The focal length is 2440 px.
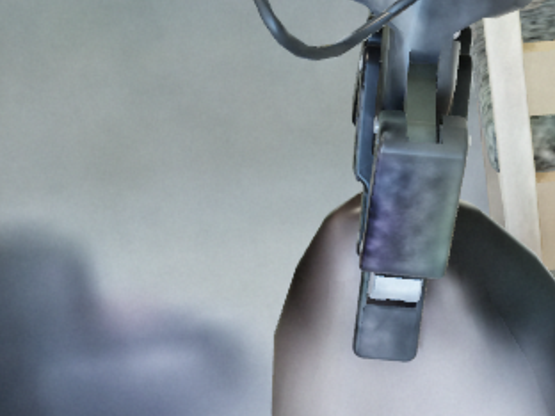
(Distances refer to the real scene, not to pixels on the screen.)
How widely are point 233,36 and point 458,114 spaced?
72.44 inches

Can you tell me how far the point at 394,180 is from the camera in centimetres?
74.8

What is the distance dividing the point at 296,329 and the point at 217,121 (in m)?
1.844

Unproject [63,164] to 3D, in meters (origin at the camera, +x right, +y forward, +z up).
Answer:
(-0.237, 2.698, 0.048)

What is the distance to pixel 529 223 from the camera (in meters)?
1.999

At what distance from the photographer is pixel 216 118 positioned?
2664 millimetres

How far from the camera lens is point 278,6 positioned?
259.9 centimetres

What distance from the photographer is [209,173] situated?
269.7 centimetres

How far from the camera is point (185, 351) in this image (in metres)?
2.808

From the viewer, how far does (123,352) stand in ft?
9.226

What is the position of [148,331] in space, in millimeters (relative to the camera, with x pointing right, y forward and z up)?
(-148, 2797, -142)

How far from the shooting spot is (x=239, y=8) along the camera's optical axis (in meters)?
2.602

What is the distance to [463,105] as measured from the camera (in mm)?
787

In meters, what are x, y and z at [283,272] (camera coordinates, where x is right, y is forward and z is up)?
(0.007, 2.753, -0.073)
